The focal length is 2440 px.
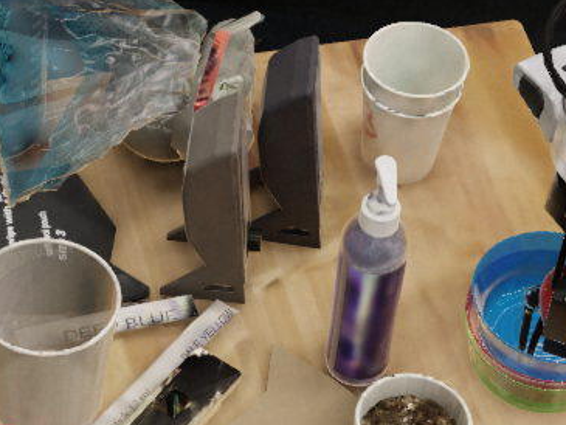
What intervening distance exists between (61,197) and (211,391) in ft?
0.634

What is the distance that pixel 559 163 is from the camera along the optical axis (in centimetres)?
158.0

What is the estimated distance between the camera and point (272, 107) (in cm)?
171.5

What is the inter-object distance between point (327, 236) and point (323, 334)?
93 millimetres

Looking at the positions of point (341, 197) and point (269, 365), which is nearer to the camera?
point (269, 365)

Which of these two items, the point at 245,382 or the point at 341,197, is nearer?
the point at 245,382

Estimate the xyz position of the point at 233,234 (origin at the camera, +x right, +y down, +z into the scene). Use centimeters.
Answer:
(-3.5, 1.6, 172.5)

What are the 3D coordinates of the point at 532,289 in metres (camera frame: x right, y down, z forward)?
(0.180, 0.055, 1.763)

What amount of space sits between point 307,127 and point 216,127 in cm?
7.9

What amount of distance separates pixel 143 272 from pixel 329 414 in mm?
186

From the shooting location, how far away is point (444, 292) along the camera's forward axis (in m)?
1.813

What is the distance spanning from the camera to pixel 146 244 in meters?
1.817

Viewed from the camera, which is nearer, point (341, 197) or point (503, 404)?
point (503, 404)

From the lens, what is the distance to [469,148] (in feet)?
6.266

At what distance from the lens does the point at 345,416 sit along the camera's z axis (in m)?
1.719

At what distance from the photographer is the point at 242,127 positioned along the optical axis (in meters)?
1.679

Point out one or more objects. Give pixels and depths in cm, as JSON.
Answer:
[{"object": "crumpled plastic bag", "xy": [154, 73], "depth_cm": 171.6}, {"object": "large translucent container", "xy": [45, 293], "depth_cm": 169.6}, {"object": "white cups", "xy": [414, 75], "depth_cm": 187.1}]

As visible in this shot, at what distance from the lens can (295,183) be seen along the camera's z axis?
1.773 meters
